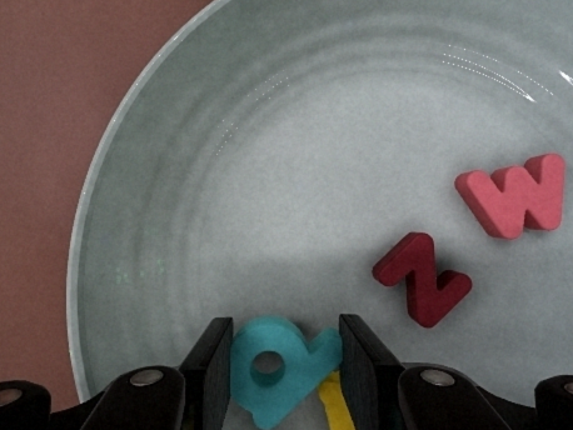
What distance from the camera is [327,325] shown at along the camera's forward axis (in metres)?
0.111

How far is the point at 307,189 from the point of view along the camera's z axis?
111 mm

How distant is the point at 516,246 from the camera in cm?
11.3

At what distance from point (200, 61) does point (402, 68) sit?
0.072 meters

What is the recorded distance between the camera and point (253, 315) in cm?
11.0

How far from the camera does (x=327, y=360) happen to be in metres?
0.091

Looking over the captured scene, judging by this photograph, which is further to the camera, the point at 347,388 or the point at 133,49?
the point at 133,49

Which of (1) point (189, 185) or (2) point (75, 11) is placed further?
(2) point (75, 11)

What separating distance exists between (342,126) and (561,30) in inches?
2.88

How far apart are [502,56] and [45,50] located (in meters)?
0.181

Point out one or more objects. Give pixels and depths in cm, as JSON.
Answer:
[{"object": "dark red letter", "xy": [410, 253], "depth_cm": 10.3}]

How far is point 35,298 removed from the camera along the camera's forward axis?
4.83 inches

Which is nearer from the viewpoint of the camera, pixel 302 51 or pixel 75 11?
pixel 302 51

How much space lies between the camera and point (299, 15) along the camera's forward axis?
0.310 ft

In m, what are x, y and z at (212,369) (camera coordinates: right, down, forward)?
(-0.015, 0.031, 0.065)

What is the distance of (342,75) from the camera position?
0.110 metres

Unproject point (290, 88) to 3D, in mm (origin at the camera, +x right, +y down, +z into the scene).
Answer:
(1, -47, 109)

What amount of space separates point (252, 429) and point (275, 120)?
0.106 metres
